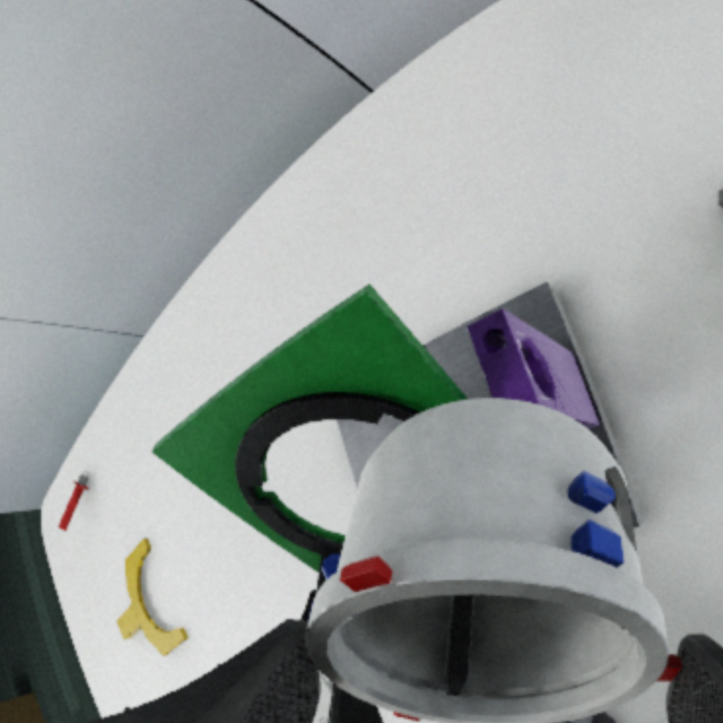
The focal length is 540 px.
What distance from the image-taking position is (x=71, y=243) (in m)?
0.49

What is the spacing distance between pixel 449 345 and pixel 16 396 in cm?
58.3

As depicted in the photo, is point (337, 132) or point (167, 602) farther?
point (167, 602)

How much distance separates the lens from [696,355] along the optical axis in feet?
0.70

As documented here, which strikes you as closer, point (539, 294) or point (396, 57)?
point (539, 294)

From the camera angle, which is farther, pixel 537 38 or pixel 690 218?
pixel 537 38

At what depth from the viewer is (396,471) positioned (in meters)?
0.11

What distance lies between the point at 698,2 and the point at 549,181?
156 millimetres

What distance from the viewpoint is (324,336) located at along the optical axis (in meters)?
0.16

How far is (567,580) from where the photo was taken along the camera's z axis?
2.97 inches

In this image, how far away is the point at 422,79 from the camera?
340 mm

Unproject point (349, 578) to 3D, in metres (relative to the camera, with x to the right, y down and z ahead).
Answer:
(-0.003, 0.035, 0.084)

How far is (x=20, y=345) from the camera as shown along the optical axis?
553 millimetres

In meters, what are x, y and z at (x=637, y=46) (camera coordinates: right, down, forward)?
(0.141, -0.194, 0.254)

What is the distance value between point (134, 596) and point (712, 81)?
1.941 feet

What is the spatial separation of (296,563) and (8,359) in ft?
1.49

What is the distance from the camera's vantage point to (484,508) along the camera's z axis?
9.2 cm

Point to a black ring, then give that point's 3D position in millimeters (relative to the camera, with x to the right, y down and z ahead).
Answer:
[257,439], at (-36, 26, 187)

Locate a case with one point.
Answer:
[502, 533]
